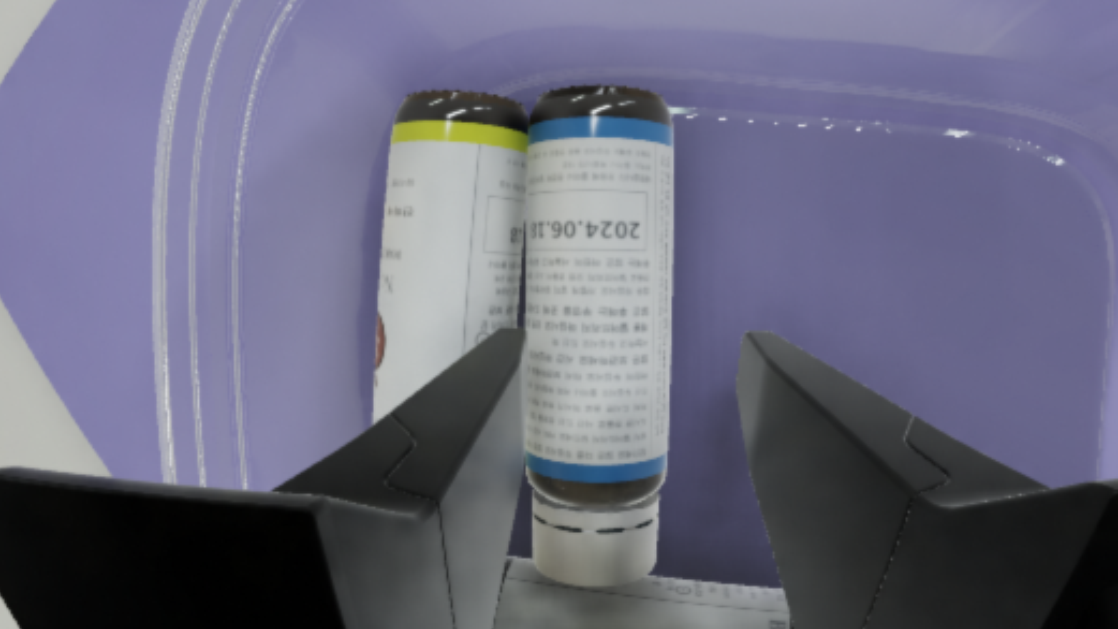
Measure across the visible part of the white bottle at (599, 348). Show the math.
Physical size ≈ 6.5 cm
Edge pixels: (599, 84), (599, 508)
Size in pixels = 508 − 84 = 424 px
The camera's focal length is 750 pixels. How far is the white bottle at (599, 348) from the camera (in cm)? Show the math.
Distance from the camera = focal length × physical size / size in pixels = 750 × 6.5 / 424 = 11.5 cm
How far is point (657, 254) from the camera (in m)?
0.12
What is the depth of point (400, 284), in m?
0.12
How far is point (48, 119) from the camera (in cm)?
15.4
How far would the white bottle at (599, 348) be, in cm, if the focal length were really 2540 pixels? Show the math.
Distance from the camera = focal length × physical size / size in pixels = 2540 × 6.5 / 424 = 38.9 cm
